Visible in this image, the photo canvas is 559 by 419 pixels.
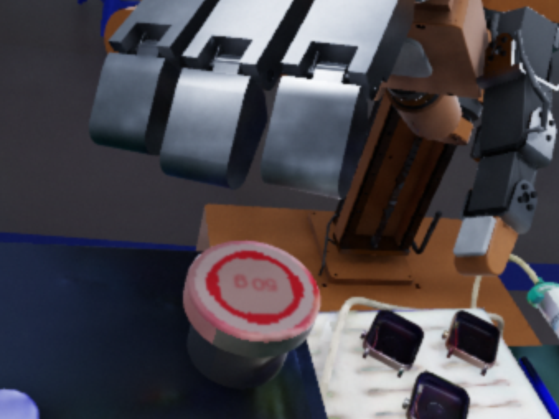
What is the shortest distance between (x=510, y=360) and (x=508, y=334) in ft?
2.260

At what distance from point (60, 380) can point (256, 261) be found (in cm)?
10.3

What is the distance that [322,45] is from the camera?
8.27 inches

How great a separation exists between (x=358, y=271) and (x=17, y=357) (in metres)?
0.854

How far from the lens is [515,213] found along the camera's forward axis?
12.96 inches

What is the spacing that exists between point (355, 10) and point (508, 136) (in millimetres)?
178

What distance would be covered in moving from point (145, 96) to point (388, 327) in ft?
0.913

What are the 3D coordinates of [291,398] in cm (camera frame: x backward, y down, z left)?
(-30.2, 9.2, -0.6)

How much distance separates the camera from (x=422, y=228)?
4.180ft

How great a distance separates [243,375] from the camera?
0.290m

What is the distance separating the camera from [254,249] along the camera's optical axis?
308mm

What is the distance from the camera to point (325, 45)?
20.9 centimetres

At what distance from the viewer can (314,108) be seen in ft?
0.658

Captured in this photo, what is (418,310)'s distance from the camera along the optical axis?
0.463m

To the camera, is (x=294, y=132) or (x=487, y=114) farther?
(x=487, y=114)

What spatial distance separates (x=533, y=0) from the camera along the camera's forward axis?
556 mm

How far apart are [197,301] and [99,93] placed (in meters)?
0.099

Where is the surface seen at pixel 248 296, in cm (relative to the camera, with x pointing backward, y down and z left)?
(-28.2, 4.0, 1.4)

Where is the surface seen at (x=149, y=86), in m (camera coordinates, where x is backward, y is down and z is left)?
(-0.229, -0.047, 0.049)
